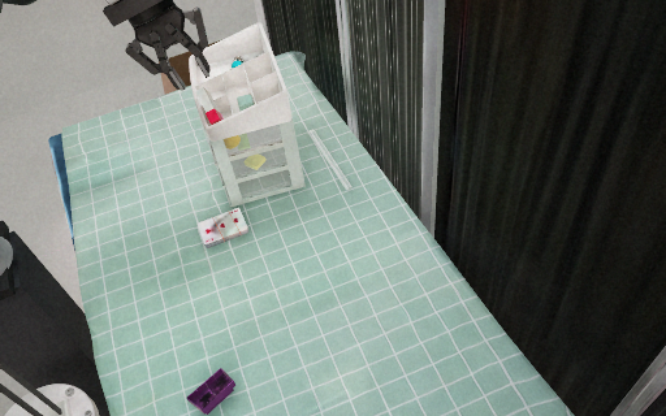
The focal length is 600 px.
Input: Measured from the camera, is the purple rectangular toy @ (x=198, y=398) farther than the surface at (x=310, y=234)? Format: JSON
Output: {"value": false}
Input: The clear plastic rod @ (x=334, y=165) is how far from the camera? Give it in mm. Format: JSON
Output: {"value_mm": 1193}
Input: What distance separates the surface at (x=523, y=401) from the purple rectangular toy @ (x=198, y=398)? Give it in mm. Format: JSON
Output: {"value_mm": 483}
Input: Distance, the surface at (x=272, y=232) to the clear plastic rod @ (x=334, y=165)? Give it in mm. Format: JSON
Output: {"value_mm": 192}
